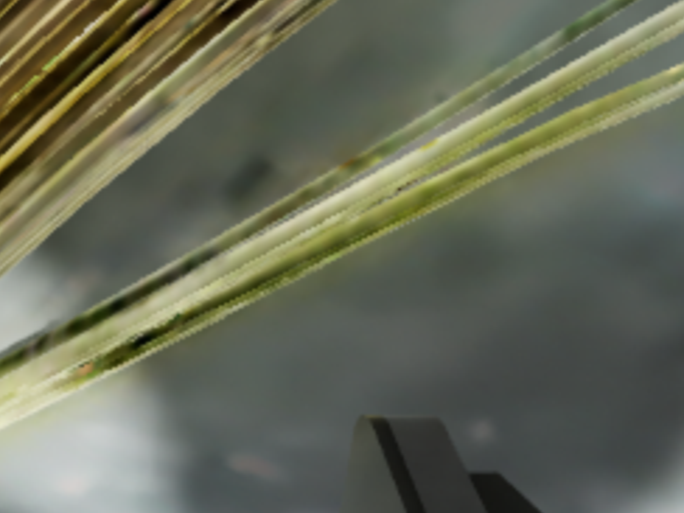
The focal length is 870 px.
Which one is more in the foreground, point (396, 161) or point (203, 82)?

Point (203, 82).

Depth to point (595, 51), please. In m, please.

0.181 meters.

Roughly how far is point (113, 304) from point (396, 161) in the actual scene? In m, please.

0.068 meters.

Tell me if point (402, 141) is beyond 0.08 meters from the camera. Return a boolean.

True

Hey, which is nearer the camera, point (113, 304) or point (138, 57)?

Point (138, 57).

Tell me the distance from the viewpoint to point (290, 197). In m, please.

0.186 meters.

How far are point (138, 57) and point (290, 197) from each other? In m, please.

0.054 meters.

